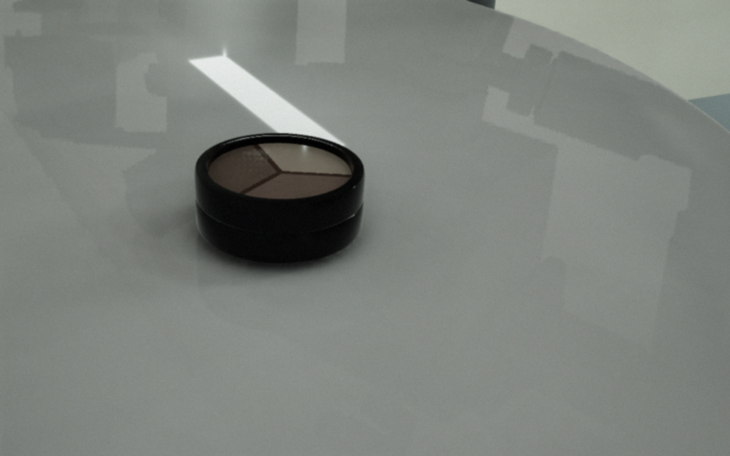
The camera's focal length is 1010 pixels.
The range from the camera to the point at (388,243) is 30.1 cm.
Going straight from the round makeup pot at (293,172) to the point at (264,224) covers 2.6 cm.
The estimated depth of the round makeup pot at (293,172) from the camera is 29.6 cm.
